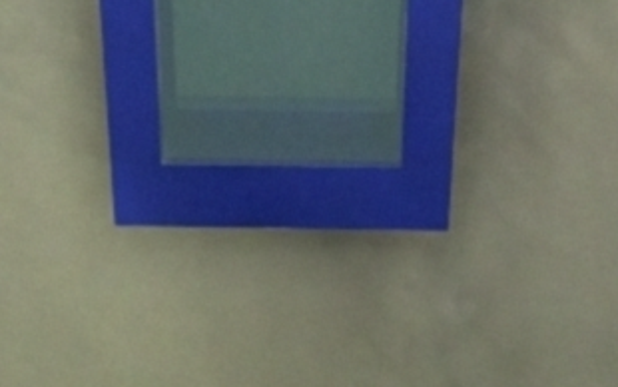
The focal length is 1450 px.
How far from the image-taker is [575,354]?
0.776 feet

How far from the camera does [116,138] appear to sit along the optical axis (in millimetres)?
194

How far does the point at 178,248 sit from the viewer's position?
22.8cm

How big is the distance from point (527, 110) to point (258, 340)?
2.30 inches

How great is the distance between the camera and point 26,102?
0.709 ft

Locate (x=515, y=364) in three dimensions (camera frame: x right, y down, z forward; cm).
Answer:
(3.4, 2.8, 23.8)

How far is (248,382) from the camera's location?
241mm

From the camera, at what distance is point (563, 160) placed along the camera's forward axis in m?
0.219

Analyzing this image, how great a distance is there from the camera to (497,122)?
0.709ft

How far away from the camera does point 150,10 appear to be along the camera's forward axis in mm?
185

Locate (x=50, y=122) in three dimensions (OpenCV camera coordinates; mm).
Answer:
(-38, -11, 218)

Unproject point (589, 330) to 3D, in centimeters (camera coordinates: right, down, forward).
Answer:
(4.5, 2.2, 23.4)

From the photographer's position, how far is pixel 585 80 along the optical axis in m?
0.212
